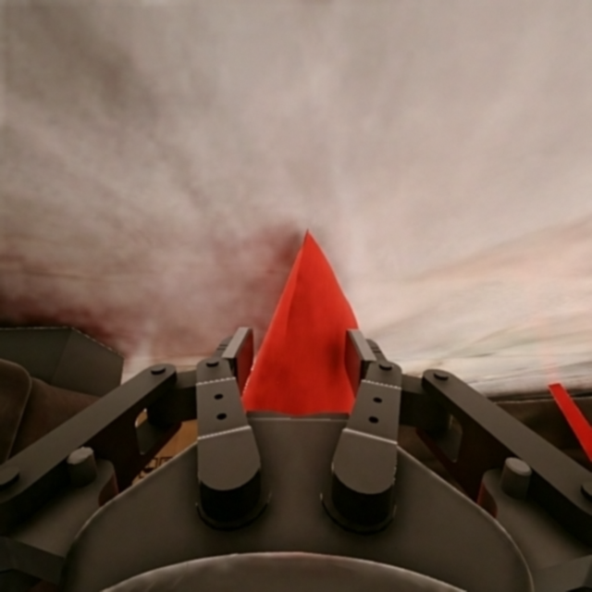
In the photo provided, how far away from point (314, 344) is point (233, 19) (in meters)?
0.126

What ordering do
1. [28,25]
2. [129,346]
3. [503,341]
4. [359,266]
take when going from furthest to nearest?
[503,341] > [129,346] > [359,266] > [28,25]

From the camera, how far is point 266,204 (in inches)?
5.93

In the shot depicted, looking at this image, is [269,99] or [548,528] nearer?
[548,528]

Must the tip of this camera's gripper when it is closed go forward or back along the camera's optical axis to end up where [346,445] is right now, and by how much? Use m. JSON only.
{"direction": "back", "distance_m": 0.091}

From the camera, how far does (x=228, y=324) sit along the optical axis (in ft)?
0.988

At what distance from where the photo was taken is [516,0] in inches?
3.27

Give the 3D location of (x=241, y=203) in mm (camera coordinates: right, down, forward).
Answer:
(-28, -47, 149)

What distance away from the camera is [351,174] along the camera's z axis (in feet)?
0.445

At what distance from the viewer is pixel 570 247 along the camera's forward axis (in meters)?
0.202

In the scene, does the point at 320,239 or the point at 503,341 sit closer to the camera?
the point at 320,239

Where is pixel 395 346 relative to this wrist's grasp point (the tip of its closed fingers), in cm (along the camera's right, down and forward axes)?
(14.0, 4.4, 26.0)

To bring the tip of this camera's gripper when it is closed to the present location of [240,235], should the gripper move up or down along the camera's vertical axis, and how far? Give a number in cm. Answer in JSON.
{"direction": "up", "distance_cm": 6.4}

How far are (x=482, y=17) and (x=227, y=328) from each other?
28.7cm

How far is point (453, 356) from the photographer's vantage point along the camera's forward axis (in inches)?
19.31

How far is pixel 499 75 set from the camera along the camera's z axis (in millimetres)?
101

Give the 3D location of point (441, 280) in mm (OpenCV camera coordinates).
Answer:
(119, -12, 238)

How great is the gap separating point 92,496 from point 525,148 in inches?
7.67

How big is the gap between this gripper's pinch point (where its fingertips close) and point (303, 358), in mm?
6

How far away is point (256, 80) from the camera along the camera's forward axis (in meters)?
0.098

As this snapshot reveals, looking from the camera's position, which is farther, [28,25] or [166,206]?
[166,206]

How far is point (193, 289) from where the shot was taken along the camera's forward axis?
0.755ft

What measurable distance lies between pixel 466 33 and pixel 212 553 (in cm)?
14.7

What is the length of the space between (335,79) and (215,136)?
49 mm

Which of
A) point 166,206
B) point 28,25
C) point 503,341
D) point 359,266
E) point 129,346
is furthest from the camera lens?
point 503,341

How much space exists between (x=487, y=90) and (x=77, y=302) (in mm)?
294

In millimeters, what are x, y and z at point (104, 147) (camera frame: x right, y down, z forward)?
(-78, -60, 117)
